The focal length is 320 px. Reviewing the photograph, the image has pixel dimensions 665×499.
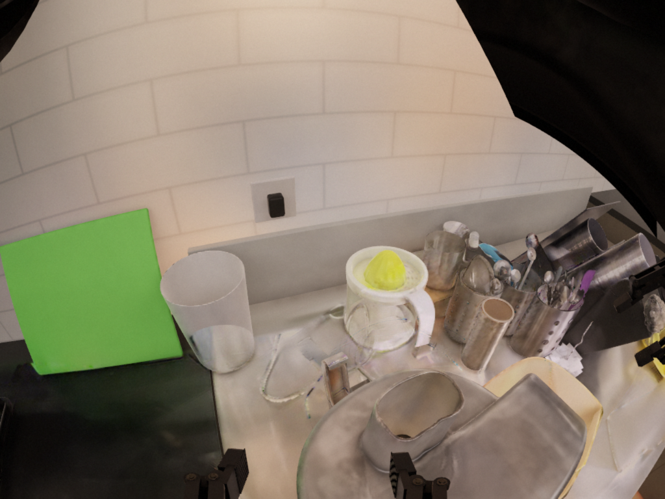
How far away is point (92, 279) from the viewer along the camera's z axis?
491 millimetres

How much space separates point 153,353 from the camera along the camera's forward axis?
0.547 meters

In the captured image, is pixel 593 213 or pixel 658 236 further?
pixel 658 236

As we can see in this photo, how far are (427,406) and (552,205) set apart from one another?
1042 millimetres

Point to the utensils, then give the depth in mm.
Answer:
(560, 289), 502 mm

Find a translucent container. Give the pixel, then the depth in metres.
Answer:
[203,291], 0.583 metres

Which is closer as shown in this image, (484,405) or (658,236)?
(484,405)

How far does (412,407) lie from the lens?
23.5 centimetres

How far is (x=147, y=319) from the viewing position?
0.537 meters

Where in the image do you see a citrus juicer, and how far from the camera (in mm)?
(389, 273), 552 mm

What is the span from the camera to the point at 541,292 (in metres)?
0.558

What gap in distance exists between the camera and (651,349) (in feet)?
0.616

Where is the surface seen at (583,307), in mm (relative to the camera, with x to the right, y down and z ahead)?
(547, 125, 530)

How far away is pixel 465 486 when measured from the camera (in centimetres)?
17.1

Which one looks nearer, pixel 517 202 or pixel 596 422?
pixel 596 422

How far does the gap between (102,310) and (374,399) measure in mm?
554

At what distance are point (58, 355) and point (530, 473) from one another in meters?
0.806

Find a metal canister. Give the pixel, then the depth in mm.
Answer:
(488,330), 488 mm

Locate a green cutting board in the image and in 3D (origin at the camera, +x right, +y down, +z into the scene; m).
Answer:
[78,276], at (-0.497, 0.053, 0.481)

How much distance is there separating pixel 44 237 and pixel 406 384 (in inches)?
26.77

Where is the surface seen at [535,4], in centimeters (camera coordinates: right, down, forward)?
(1.5, -1.8, 1.5)

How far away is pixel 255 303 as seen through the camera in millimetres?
710
